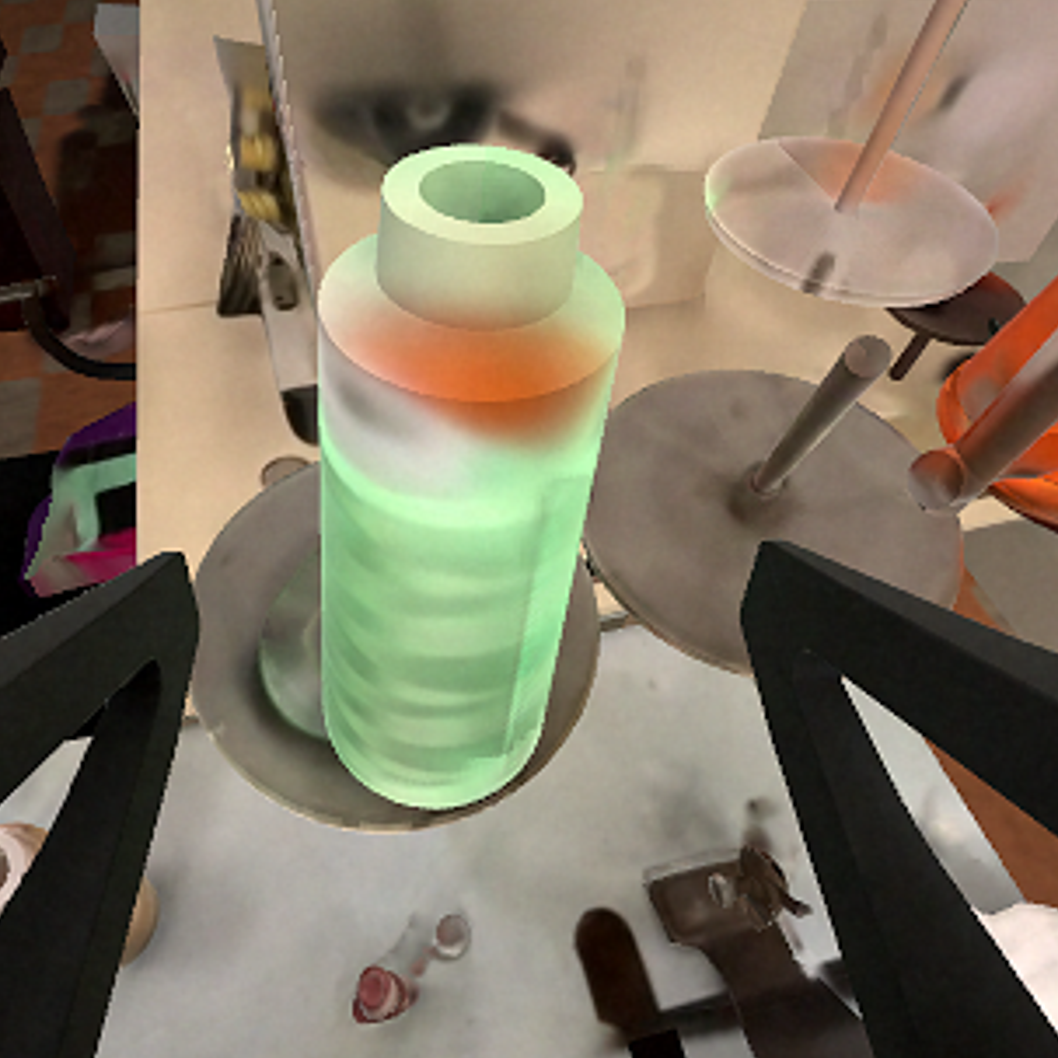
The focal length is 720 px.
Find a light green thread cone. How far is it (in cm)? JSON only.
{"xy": [413, 661], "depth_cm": 11.8}
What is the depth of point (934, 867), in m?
0.074
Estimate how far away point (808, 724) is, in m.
0.083
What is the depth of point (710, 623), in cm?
19.5
